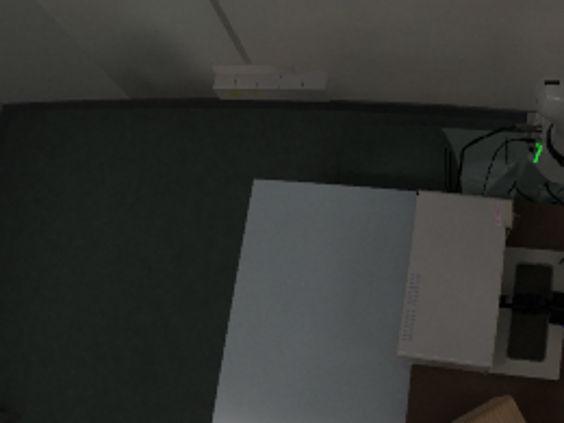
Depth reading at point <437, 222> (m)? Return JSON. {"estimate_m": 1.33}
What is the distance between the camera and the white toaster oven seen at <439, 300> (m)? Return JSON. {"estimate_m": 1.28}
how far is it the white toaster oven seen at <439, 300> to point <163, 367>
[m] Return JSON. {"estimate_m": 1.40}
Which of the two, point <478, 283> or point <163, 367>, is further from the camera? Return JSON. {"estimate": "point <163, 367>"}
Determine the distance from point <63, 350> to point <434, 350>. [m] Return JSON. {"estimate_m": 1.77}
what depth is point <434, 350> at
[m] Return JSON. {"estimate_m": 1.25}
Where along the depth axis is point <87, 411>, counting from the camera (m)? Return JSON. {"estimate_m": 2.37}
